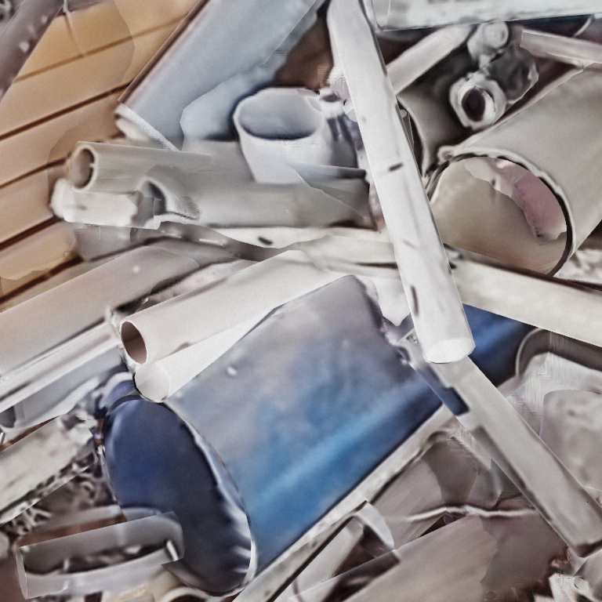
Operator: How much distance separates the camera from pixel column 189, row 68, in meters? Round it. Tell me briefly.
Robot: Close to 0.58 metres.
Operator: What's the z-distance of pixel column 563, row 183 from the camera, in meters? Round it. Answer in a sentence.
Robot: Pixel column 563, row 183 sits about 0.55 metres away.
Operator: If I drew a straight line from pixel column 507, row 232 to pixel column 563, row 183, how long would it be, in meters? Round it. Answer in a sentence.
Robot: That's roughly 0.12 metres.
Operator: Let me know the depth of pixel column 468, row 231. Use meters. Round it. Answer in a sentence.
Robot: It's about 0.64 metres away.
Operator: Can you tell how far pixel column 561, row 264 is from the camera, in meters? Round it. Answer in a sentence.
Robot: Pixel column 561, row 264 sits about 0.57 metres away.
Operator: how far between pixel column 468, row 231 and pixel column 561, row 264
Use meters. Round it. Tell me briefly.
Robot: ~0.09 metres
